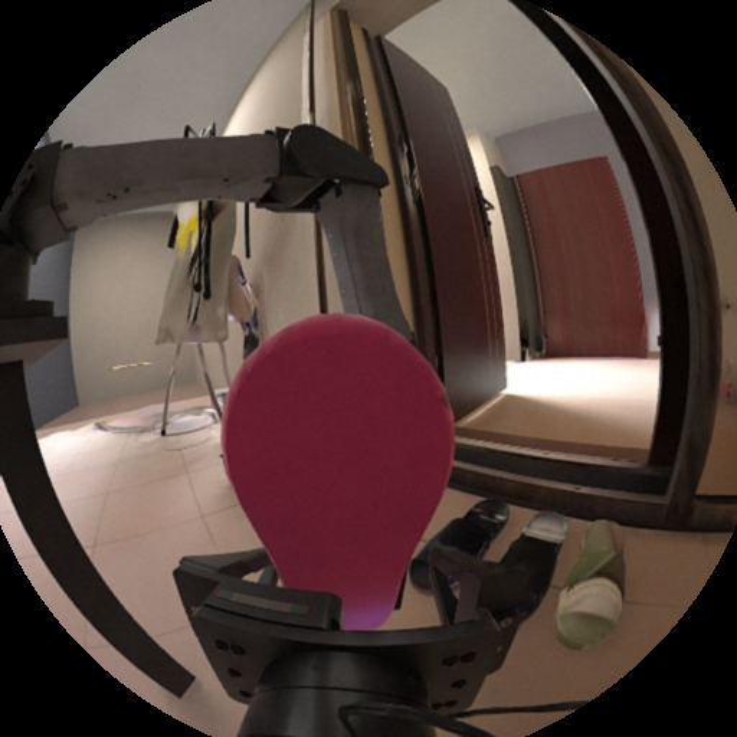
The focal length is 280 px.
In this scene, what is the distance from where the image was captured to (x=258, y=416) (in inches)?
3.36

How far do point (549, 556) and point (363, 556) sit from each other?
32.3cm

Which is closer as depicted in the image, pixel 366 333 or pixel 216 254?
pixel 366 333

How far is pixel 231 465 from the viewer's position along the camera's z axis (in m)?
0.091

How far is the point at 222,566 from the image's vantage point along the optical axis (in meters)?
0.083

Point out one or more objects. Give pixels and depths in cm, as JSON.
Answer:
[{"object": "stand", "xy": [218, 300], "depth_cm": 92.0}, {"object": "green slipper", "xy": [602, 543], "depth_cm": 25.6}, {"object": "door", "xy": [454, 328], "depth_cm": 96.0}, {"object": "pink slipper", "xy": [328, 500], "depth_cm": 9.9}]

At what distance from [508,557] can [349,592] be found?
281 mm

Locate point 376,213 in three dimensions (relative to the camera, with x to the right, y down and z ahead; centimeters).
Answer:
(0.9, -17.0, 27.0)

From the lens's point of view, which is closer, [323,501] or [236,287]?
[323,501]

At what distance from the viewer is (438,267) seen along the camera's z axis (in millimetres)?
891

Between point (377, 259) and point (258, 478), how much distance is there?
246 millimetres

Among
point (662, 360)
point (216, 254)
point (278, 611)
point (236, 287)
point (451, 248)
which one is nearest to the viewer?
point (278, 611)

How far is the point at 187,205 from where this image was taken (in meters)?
0.726

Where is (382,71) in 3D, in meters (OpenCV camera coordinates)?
(0.067, -1.449, 0.778)

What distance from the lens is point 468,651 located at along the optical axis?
0.162ft

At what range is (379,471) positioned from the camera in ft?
0.315

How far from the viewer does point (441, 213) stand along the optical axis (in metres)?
0.923

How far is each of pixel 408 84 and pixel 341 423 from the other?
1611 millimetres
